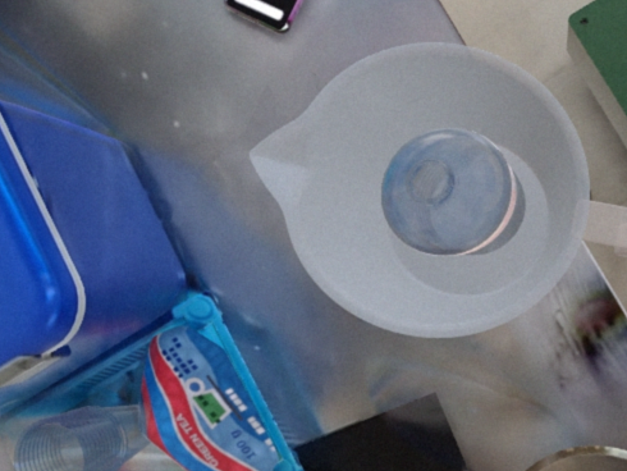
### Where along the depth axis is pixel (86, 388), counting from the camera?
a: 918 mm b: 1637 mm
a: 918 mm

### Estimate the real-world distance between pixel (28, 155) and the clear plastic water bottle @ (467, 191).
a: 351 mm b: 215 mm
a: 351 mm

### depth of the clear plastic water bottle @ (467, 191)
a: 558 mm b: 1122 mm c: 278 mm
a: 558 mm

